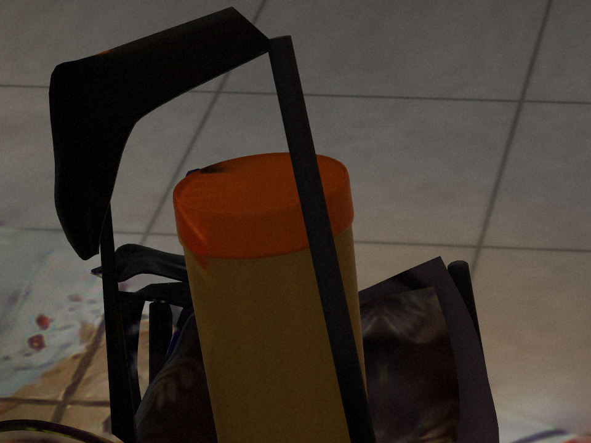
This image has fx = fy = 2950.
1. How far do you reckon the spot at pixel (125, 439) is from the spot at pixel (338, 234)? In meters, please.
They're about 0.20 meters apart.
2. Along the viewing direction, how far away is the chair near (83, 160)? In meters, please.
Maybe 1.73 meters.
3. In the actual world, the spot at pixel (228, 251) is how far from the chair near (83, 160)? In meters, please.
Somewhere around 0.17 meters.
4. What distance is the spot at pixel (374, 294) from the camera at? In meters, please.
Around 2.12 meters.
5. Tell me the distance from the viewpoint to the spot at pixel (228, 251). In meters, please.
Estimated at 1.87 meters.
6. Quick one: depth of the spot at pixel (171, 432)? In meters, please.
1.99 meters or so.
